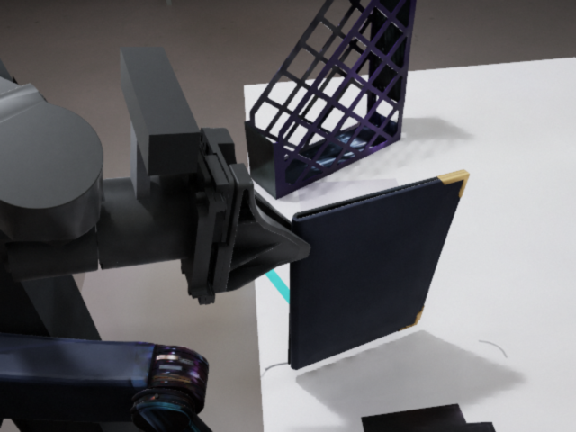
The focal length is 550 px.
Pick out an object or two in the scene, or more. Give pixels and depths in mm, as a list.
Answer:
- black notebook (329, 302): 494 mm
- dark magazine file holder (389, 32): 807 mm

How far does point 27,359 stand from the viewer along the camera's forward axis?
819mm

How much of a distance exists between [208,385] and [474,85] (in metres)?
0.97

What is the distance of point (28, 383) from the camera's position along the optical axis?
80.2 cm

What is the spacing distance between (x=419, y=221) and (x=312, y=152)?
0.43 metres

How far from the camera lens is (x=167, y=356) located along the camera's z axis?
2.750ft

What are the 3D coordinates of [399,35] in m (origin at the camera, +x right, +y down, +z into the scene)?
(0.161, -0.261, 0.793)

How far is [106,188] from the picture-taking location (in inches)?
12.99

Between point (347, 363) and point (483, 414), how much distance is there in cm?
14.1

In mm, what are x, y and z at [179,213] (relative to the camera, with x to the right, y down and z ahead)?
(-67, -1, 337)

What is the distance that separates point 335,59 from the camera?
71.1 cm

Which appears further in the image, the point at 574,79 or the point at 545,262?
the point at 574,79

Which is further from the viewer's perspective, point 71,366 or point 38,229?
point 71,366

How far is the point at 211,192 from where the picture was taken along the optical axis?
32.2 cm

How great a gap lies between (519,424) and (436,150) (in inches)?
17.91

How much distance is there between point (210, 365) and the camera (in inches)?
57.90

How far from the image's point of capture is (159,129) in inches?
10.46

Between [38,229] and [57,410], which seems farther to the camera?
[57,410]
